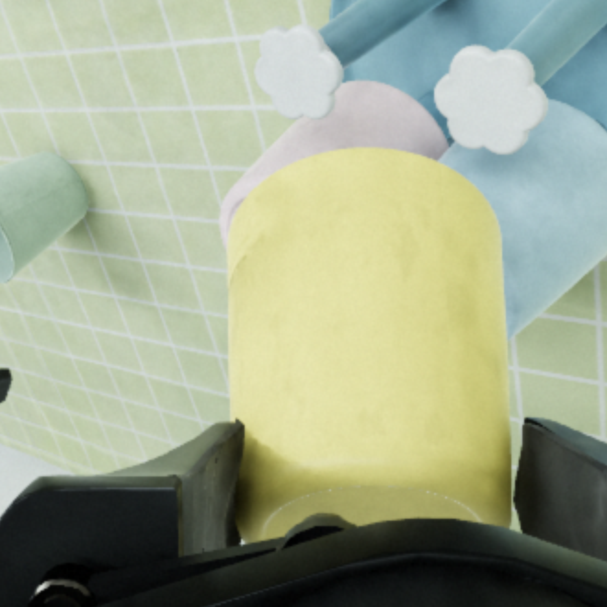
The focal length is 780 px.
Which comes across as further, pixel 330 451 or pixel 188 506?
pixel 330 451

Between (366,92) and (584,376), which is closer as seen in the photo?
(366,92)

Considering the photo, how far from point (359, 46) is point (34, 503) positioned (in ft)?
0.683

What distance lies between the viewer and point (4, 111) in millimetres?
576

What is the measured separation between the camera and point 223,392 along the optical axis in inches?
24.55

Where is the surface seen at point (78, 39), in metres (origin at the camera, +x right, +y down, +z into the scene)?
(-0.144, -0.169, 0.492)

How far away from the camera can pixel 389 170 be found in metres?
0.183

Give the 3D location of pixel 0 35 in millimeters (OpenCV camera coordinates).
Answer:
(-209, -185, 531)

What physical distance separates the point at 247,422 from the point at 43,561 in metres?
0.064

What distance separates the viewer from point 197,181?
0.505 m

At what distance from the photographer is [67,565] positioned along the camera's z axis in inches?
3.91

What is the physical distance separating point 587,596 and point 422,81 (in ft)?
1.074

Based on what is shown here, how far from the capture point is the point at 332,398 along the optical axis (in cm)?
15.0

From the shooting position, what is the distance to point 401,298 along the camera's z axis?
0.531 feet

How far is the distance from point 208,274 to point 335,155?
37.3 centimetres

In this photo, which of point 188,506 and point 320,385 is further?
point 320,385

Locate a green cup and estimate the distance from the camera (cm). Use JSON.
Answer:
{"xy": [32, 214], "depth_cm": 52.8}

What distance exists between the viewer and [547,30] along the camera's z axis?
242mm
